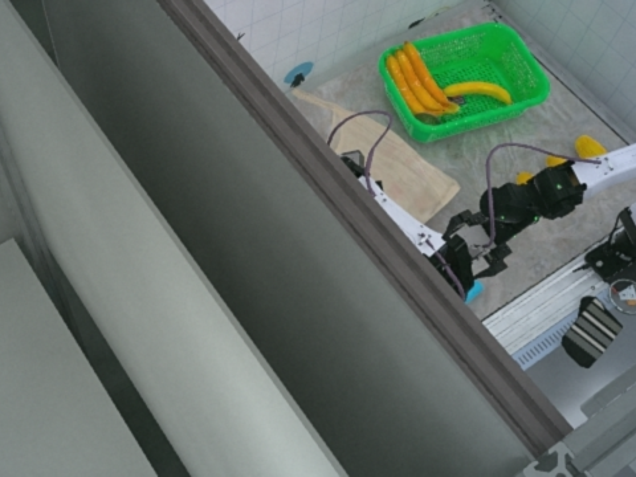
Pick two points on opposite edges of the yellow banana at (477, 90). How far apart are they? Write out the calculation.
True span ≈ 15.5 cm
Edges: (447, 86), (510, 95)
Span in pixels = sqrt((510 - 447)^2 + (95 - 86)^2) = 64 px
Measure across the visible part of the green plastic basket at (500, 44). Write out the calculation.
True span ≈ 25.2 cm
Edges: (451, 31), (478, 126)
Span in pixels = sqrt((478 - 451)^2 + (126 - 31)^2) = 99 px
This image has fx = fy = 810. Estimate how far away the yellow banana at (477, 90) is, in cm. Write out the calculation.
Depth = focal length * true span / span in pixels = 810 * 15.5 / 64 = 196.2 cm
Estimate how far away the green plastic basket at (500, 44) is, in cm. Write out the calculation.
Depth = focal length * true span / span in pixels = 810 * 25.2 / 99 = 206.2 cm
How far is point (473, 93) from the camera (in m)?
2.024
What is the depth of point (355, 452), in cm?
106.1
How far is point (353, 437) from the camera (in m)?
1.039
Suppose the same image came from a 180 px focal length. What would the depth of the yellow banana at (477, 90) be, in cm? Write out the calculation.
Depth = focal length * true span / span in pixels = 180 * 15.5 / 64 = 43.6 cm
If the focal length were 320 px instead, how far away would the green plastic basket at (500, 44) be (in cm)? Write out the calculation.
Depth = focal length * true span / span in pixels = 320 * 25.2 / 99 = 81.5 cm
